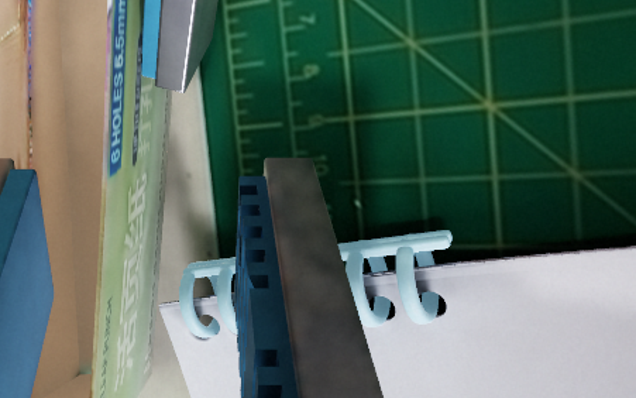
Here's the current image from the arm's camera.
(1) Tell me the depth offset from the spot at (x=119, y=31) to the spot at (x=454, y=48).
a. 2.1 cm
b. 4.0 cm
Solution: a. 2.1 cm
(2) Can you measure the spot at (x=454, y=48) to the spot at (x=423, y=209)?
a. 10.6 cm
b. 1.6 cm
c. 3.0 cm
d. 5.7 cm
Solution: c. 3.0 cm
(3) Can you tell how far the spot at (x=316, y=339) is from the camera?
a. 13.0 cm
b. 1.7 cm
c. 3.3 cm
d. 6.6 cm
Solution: d. 6.6 cm
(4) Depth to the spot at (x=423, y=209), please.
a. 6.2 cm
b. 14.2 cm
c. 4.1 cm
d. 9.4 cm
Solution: b. 14.2 cm
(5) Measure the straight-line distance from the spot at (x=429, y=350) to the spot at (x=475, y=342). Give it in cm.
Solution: 0.9 cm
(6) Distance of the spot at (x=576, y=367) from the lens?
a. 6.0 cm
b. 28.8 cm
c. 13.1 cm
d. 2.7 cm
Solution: c. 13.1 cm
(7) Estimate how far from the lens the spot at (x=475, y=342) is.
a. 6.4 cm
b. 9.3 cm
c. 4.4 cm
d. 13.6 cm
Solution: d. 13.6 cm
